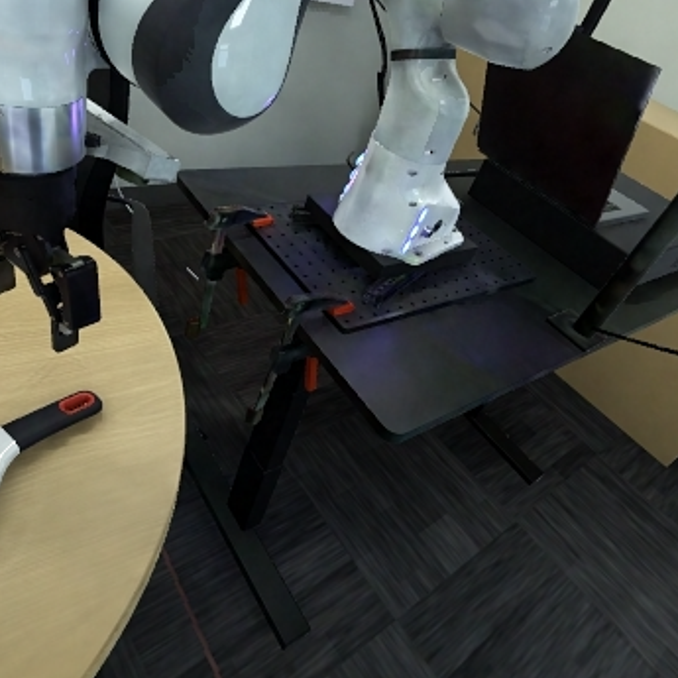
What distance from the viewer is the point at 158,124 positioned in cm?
196.8

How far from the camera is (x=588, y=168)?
96.6cm

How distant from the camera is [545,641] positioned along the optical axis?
134.2 cm

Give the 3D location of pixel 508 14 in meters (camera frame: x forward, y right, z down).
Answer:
(0.571, 0.178, -0.343)

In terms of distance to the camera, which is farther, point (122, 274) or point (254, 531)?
point (254, 531)

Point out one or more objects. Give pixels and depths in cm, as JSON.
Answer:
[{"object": "open laptop", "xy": [590, 89], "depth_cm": 87.2}]

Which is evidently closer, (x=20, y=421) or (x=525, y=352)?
(x=20, y=421)

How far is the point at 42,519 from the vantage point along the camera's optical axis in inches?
20.08

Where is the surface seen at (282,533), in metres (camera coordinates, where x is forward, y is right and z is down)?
(1.330, -0.139, 0.465)

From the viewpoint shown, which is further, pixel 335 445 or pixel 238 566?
pixel 335 445

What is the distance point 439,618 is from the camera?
1301 millimetres

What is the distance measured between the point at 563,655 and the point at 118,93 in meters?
1.561

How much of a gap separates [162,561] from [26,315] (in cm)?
72.7

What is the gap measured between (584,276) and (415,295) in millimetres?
437

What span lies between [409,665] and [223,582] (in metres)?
0.436

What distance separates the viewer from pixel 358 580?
1305 millimetres

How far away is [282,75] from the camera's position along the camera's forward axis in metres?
0.340

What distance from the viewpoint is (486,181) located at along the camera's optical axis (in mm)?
1182
